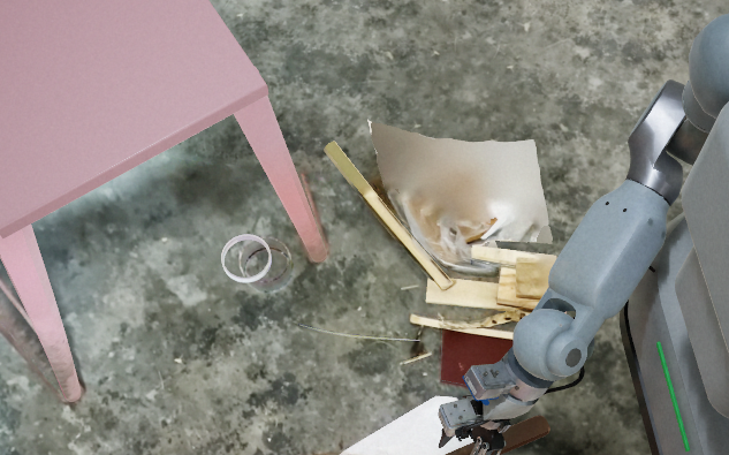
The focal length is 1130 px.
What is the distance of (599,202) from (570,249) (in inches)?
3.04

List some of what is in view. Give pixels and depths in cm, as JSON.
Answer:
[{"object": "pale wood offcut", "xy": [500, 260], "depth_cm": 189.0}, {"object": "long narrow wooden strip", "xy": [408, 244], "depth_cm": 189.9}, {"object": "long thin pale wood slat", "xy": [506, 335], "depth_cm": 184.8}, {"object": "white tape roll", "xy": [228, 244], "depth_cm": 192.2}, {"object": "large curved sheet", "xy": [441, 194], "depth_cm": 192.0}]

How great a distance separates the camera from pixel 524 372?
1555mm

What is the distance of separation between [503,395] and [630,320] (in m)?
0.297

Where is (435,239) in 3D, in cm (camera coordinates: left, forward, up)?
(-12.0, 189.4, -1.9)

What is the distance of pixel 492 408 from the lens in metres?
1.566

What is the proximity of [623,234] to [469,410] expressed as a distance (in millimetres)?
334

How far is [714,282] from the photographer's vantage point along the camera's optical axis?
3.967ft

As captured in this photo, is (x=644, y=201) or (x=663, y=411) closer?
(x=644, y=201)

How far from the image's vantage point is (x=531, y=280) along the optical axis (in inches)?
73.25

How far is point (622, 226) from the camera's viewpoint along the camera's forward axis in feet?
4.931

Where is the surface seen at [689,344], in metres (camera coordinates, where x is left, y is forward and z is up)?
(-0.451, 1.571, -0.163)

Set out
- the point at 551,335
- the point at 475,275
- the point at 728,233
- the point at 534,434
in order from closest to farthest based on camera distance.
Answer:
the point at 728,233
the point at 551,335
the point at 534,434
the point at 475,275

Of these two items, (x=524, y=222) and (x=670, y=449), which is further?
(x=524, y=222)

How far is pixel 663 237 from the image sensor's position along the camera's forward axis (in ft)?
5.003

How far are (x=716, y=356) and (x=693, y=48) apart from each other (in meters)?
0.350

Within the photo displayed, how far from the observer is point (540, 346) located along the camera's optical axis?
4.884 feet

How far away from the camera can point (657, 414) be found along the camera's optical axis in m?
1.666
